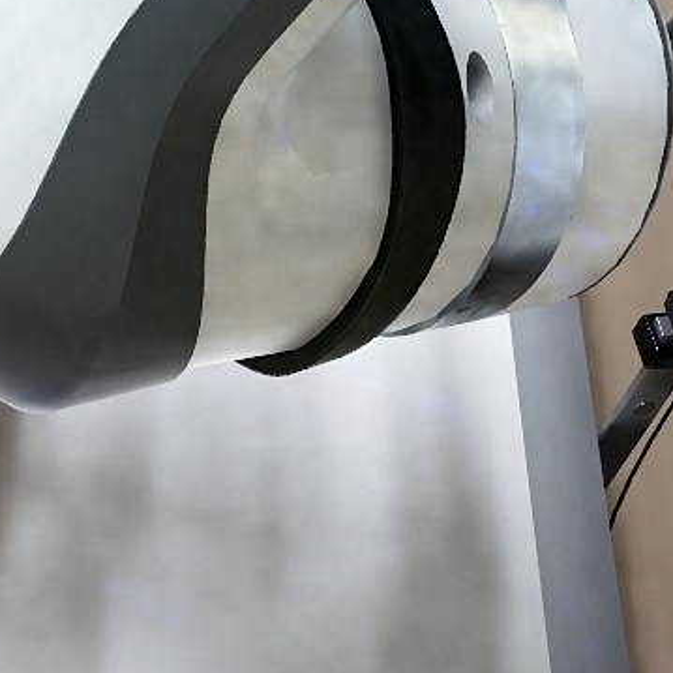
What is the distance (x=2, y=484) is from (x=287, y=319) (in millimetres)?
373

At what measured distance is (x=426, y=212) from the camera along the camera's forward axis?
1.220 ft

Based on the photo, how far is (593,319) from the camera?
1.69 m

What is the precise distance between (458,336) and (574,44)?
1.328ft

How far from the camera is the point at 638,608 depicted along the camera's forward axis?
5.115 feet

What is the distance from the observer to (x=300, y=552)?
2.410 ft

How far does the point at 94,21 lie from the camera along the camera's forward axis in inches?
12.51

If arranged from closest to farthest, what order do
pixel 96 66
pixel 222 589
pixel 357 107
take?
pixel 96 66, pixel 357 107, pixel 222 589

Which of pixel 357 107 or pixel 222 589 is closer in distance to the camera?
pixel 357 107

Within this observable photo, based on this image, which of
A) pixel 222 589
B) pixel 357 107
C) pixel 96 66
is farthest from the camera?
pixel 222 589

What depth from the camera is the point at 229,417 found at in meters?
0.76

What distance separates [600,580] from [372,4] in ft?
1.43

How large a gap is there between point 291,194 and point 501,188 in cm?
5.4

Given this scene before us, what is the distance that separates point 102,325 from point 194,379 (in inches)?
16.66

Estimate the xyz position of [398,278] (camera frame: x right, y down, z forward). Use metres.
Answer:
(0.012, -0.011, 0.377)

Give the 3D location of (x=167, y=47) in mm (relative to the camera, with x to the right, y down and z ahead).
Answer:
(-27, -46, 311)

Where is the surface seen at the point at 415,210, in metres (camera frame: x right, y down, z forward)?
(0.015, -0.024, 0.369)

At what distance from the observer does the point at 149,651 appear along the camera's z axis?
2.310 ft

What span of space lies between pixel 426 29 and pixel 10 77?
0.08m

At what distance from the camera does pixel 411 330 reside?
41.8 cm

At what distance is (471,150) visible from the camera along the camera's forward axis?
0.38 metres

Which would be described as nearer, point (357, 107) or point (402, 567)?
point (357, 107)
